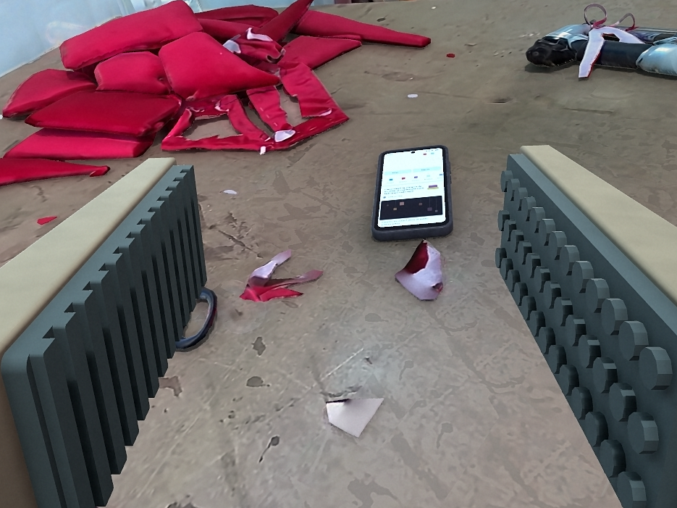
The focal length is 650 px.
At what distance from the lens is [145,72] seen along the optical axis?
102.4cm

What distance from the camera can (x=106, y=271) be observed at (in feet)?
0.20

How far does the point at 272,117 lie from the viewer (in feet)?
3.03

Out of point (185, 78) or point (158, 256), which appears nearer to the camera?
point (158, 256)

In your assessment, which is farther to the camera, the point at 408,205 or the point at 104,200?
the point at 408,205

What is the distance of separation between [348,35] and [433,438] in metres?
0.84

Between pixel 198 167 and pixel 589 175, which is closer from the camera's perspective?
pixel 589 175

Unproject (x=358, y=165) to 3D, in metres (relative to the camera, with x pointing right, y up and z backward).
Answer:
(0.024, 0.107, -0.786)

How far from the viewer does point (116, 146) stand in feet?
3.06

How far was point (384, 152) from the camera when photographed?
30.44 inches

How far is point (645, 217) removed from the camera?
2.65 inches

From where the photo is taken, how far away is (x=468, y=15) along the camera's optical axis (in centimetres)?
114.7

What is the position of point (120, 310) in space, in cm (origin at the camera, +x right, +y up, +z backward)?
(-2.2, -0.6, -6.5)

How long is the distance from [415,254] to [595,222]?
21.73 inches

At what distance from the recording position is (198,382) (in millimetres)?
537

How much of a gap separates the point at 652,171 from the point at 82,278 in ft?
2.31

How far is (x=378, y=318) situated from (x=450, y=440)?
140mm
